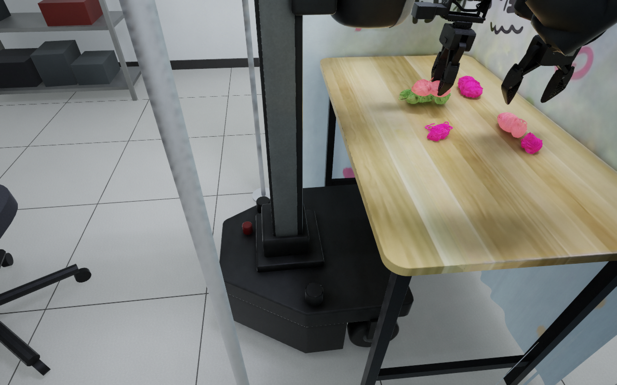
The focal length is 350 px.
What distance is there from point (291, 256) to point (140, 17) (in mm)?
971

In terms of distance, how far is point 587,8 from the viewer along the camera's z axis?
1.389 ft

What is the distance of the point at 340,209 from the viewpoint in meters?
1.36

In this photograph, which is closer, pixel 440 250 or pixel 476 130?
pixel 440 250

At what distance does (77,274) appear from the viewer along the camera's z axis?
4.561 feet

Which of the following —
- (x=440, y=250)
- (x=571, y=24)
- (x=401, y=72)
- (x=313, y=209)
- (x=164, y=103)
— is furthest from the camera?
(x=313, y=209)

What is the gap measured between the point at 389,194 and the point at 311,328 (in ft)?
1.86

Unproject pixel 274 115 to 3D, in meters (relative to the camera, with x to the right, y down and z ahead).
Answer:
(-0.079, -0.182, 0.827)

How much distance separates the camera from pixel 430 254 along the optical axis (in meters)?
0.61

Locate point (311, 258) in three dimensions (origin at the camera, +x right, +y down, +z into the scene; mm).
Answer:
(9, 216, 1136)

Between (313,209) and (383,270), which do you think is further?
(313,209)

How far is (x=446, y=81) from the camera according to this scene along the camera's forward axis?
90.7 centimetres

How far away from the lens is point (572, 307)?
0.86m

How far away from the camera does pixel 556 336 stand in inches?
36.30

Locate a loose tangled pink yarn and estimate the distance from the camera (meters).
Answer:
(443, 132), 0.885 meters

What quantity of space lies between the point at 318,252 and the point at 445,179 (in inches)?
20.46

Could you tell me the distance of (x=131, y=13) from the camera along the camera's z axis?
227 mm

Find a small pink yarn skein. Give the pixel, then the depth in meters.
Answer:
(529, 140), 0.846 meters

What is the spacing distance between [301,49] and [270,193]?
15.96 inches

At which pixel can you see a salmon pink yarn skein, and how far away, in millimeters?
(421,85), 953 millimeters
